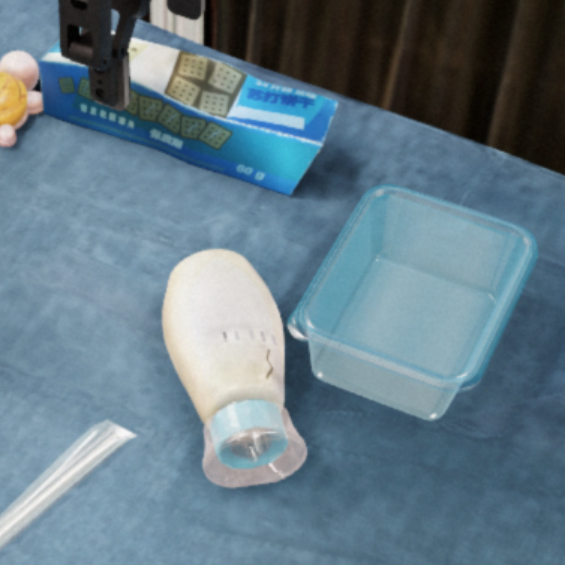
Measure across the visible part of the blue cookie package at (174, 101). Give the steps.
Physical size ≈ 20.9 cm
Opposite edges: (41, 56), (318, 151)
Apparent size = √((318 − 41)² + (151 − 56)²) = 293 px
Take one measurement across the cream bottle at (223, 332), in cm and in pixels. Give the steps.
Physical size ≈ 7.2 cm
Opposite edges: (166, 345), (281, 319)
Apparent size = √((281 − 166)² + (345 − 319)²) = 118 px
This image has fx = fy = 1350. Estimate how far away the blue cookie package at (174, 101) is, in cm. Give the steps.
Depth = focal length × physical size / apparent size = 1350 × 20.9 / 293 = 96.3 cm
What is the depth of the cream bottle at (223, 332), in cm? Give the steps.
Depth = focal length × physical size / apparent size = 1350 × 7.2 / 118 = 82.4 cm
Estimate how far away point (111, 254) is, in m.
0.901
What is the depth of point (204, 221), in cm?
91.6
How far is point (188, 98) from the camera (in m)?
0.923
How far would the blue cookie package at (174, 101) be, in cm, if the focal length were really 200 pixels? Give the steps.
Depth = focal length × physical size / apparent size = 200 × 20.9 / 293 = 14.3 cm
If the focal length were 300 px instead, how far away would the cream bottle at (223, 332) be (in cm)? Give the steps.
Depth = focal length × physical size / apparent size = 300 × 7.2 / 118 = 18.3 cm
